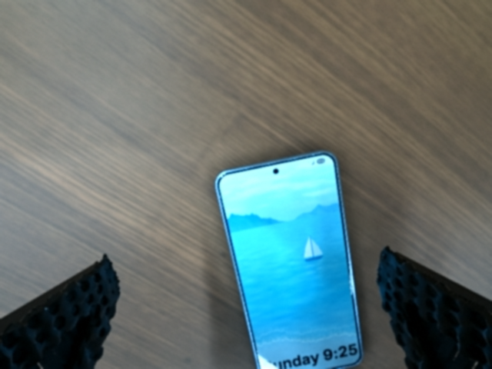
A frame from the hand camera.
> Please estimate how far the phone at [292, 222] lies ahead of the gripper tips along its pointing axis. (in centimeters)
6.1 centimetres.
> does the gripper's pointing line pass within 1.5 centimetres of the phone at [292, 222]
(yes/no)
No.
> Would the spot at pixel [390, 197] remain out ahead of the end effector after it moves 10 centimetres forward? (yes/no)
No.
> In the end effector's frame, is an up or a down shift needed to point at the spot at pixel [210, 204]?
Down.
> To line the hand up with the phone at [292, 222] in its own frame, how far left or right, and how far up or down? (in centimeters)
2.8 centimetres to the right, 2.5 centimetres down.
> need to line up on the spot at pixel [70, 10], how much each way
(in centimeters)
8.9 centimetres to the left, 8.3 centimetres up.
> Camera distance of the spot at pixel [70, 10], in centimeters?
14.1 centimetres.
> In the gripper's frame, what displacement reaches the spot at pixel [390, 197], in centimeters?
9.2 centimetres to the right, 1.7 centimetres down, 7.6 centimetres forward.
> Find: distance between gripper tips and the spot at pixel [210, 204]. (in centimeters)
7.5 centimetres.
